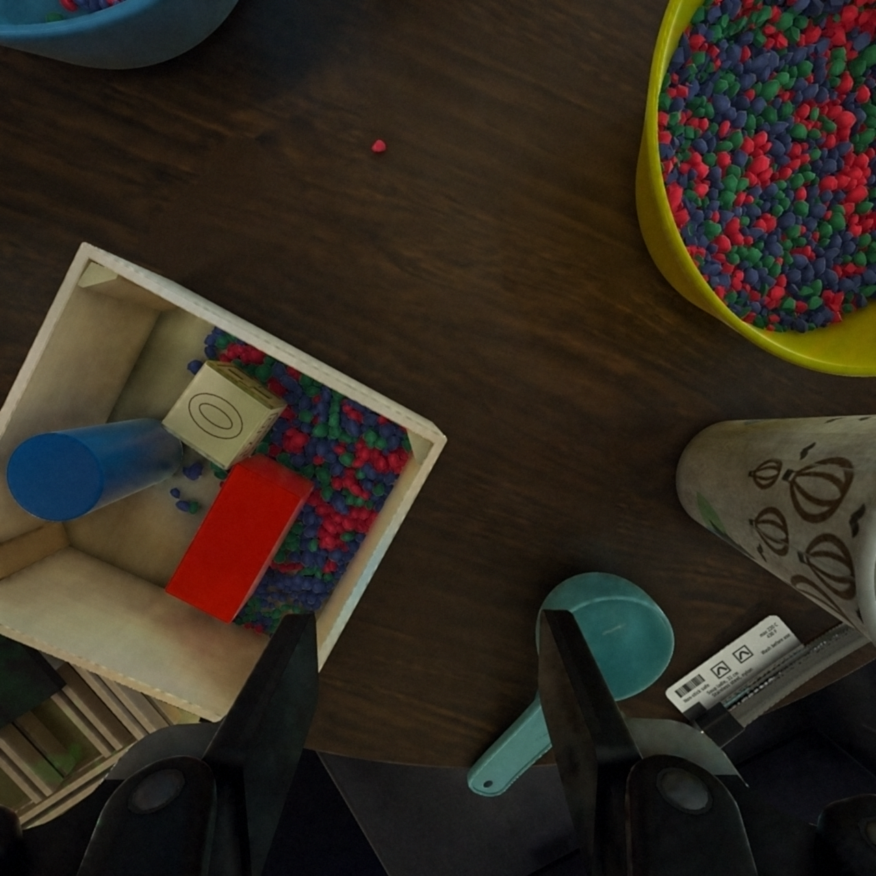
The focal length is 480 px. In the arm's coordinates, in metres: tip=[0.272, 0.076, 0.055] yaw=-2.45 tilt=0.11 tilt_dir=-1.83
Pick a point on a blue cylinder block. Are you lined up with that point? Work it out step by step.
Blue cylinder block: pixel (91, 469)
Going straight down, the gripper lands at: (409, 499)
Gap right in the picture ≈ -0.104 m
Gap up in the picture ≈ 0.029 m
Picture right, in the arm's axes = (cos(yaw), sin(yaw)) = (cos(-2.45), sin(-2.45)) = (-0.770, -0.638)
Picture up, in the arm's axes = (-sin(yaw), cos(yaw)) = (0.638, -0.770)
Move = gap right * picture right + gap up * picture up = -0.104 * (-0.770, -0.638) + 0.029 * (0.638, -0.770) = (0.099, 0.044) m
Goal = tip + move = (0.272, 0.076) + (0.099, 0.044) = (0.371, 0.120) m
Length of the move = sqrt(0.099^2 + 0.044^2) = 0.108 m
Lined up (within 0.02 m)? 0.108 >= 0.02, so no
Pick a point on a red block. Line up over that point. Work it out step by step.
Red block: pixel (228, 583)
Going straight down, the gripper lands at: (409, 499)
Gap right in the picture ≈ -0.073 m
Gap up in the picture ≈ -0.022 m
Picture right, in the arm's axes = (cos(yaw), sin(yaw)) = (cos(-2.45), sin(-2.45)) = (-0.770, -0.638)
Picture up, in the arm's axes = (-sin(yaw), cos(yaw)) = (0.638, -0.770)
Move = gap right * picture right + gap up * picture up = -0.073 * (-0.770, -0.638) + (-0.022) * (0.638, -0.770) = (0.042, 0.064) m
Goal = tip + move = (0.272, 0.076) + (0.042, 0.064) = (0.314, 0.140) m
Length of the move = sqrt(0.042^2 + 0.064^2) = 0.077 m
Already lined up (within 0.02 m)? 0.077 >= 0.02, so no
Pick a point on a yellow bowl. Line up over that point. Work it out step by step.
Yellow bowl: pixel (845, 343)
Going straight down, the gripper lands at: (409, 499)
Gap right in the picture ≈ 0.174 m
Gap up in the picture ≈ 0.071 m
Picture right, in the arm's axes = (cos(yaw), sin(yaw)) = (cos(-2.45), sin(-2.45)) = (-0.770, -0.638)
Picture up, in the arm's axes = (-sin(yaw), cos(yaw)) = (0.638, -0.770)
Move = gap right * picture right + gap up * picture up = 0.174 * (-0.770, -0.638) + 0.071 * (0.638, -0.770) = (-0.089, -0.166) m
Goal = tip + move = (0.272, 0.076) + (-0.089, -0.166) = (0.183, -0.090) m
Length of the move = sqrt((-0.089)^2 + (-0.166)^2) = 0.188 m
Already lined up (within 0.02 m)? 0.188 >= 0.02, so no
